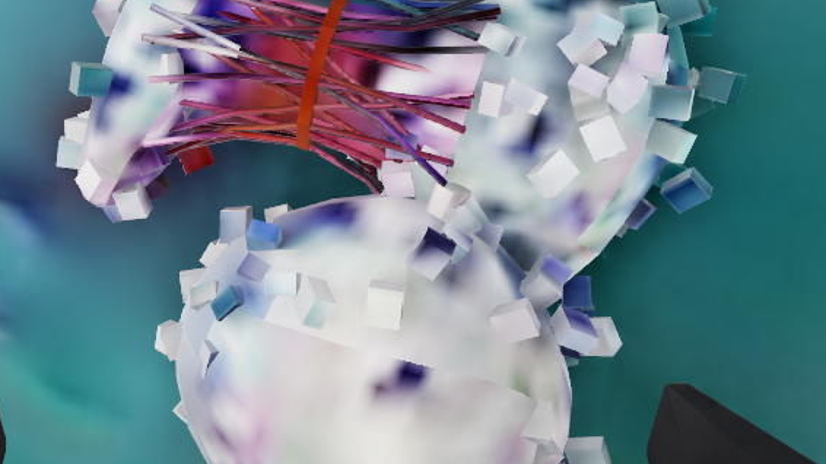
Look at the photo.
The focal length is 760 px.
**fingertips to the spot at pixel (771, 400) under 2 in? Reply YES or NO.**
NO

**Distance the end effector must still advance to draw level with the spot at pixel (709, 294)? Reply in plain English.**
Looks like 1.5 in.

**Relative to the gripper, how far over to the left or right is the spot at pixel (709, 294)? Reply in plain English.**
2.9 in right, roughly.

